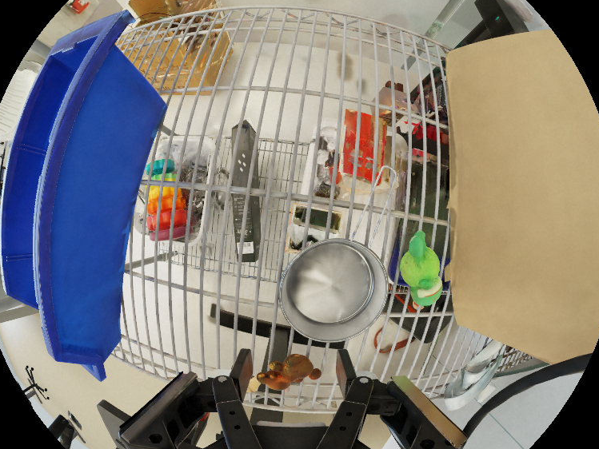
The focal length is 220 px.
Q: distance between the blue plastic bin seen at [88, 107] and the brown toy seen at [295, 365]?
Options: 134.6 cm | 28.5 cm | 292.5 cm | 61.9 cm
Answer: 28.5 cm
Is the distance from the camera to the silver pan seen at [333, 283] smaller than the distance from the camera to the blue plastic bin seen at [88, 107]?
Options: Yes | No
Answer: No
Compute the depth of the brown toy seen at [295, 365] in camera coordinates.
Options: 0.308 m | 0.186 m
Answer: 0.186 m
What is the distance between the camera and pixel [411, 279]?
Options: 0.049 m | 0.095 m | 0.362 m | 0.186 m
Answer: 0.186 m
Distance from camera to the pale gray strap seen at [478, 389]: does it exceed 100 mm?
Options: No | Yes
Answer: Yes
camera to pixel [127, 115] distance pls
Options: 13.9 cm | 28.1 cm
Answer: 13.9 cm
